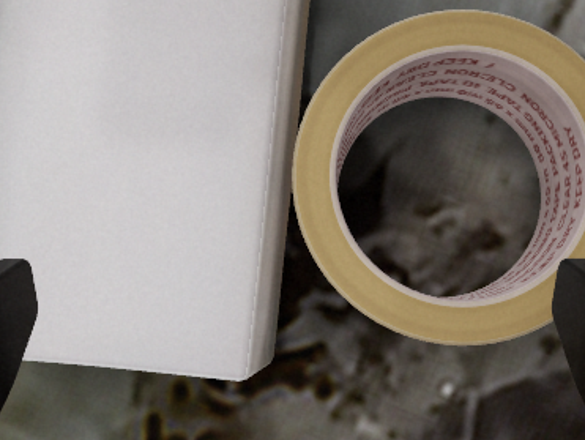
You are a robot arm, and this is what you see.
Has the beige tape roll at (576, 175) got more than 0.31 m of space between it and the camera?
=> No.
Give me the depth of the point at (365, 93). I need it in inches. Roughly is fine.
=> 8 in.
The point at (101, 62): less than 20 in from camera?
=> Yes.
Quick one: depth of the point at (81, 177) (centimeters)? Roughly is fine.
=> 21 cm.
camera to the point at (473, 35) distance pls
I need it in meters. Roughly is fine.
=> 0.21 m.
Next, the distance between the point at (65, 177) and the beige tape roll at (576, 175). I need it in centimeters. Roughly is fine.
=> 15 cm.
